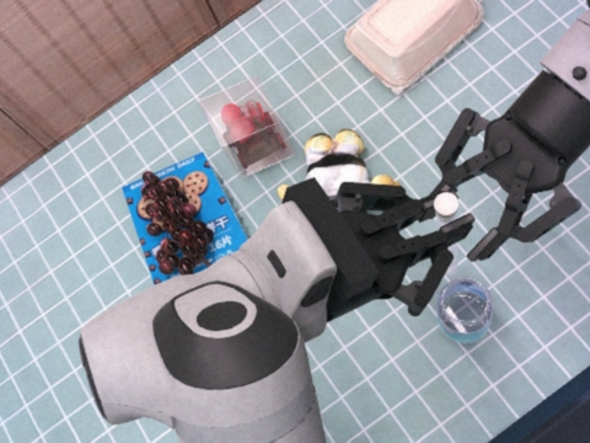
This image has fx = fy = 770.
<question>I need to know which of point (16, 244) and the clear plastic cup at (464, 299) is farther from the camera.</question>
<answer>point (16, 244)</answer>
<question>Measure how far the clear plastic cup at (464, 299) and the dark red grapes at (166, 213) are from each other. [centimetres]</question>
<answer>~39.3 centimetres</answer>
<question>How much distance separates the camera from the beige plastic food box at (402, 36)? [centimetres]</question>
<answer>~104.5 centimetres</answer>
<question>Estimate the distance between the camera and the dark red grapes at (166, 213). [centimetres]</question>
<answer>~99.4 centimetres</answer>
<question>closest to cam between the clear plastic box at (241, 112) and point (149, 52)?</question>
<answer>the clear plastic box at (241, 112)</answer>
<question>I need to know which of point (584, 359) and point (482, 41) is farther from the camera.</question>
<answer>point (482, 41)</answer>
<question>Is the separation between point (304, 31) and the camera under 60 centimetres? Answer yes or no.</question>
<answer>no</answer>
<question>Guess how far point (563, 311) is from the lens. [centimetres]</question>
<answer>~94.0 centimetres</answer>
